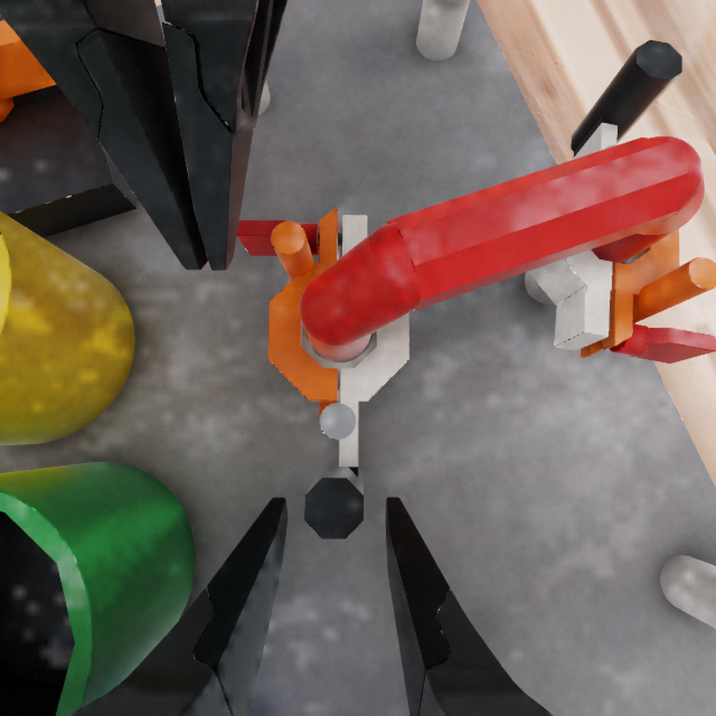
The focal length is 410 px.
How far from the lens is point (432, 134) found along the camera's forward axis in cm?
22.1

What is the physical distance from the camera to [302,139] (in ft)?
0.719

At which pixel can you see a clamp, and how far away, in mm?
[328,511], 118 mm

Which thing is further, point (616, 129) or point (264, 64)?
point (616, 129)

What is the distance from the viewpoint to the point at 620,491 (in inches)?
7.51

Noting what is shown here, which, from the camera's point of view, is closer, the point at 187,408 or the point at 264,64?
the point at 264,64

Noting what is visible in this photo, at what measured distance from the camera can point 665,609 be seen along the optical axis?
18.2cm

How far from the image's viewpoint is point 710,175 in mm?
237

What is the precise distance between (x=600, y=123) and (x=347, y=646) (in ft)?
0.796

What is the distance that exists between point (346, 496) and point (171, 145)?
102 millimetres

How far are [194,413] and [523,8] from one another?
30.7cm

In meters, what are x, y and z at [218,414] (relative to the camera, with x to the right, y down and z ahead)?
(-0.065, 0.027, 0.193)

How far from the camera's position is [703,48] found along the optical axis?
252 mm

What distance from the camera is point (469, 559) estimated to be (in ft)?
0.604

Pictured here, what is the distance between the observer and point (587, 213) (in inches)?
3.97

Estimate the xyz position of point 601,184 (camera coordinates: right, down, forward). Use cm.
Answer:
(6.0, -4.3, 10.1)

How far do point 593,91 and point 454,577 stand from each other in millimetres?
281

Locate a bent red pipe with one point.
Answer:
(499, 220)

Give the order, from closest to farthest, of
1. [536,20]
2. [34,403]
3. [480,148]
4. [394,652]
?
[34,403] < [394,652] < [480,148] < [536,20]
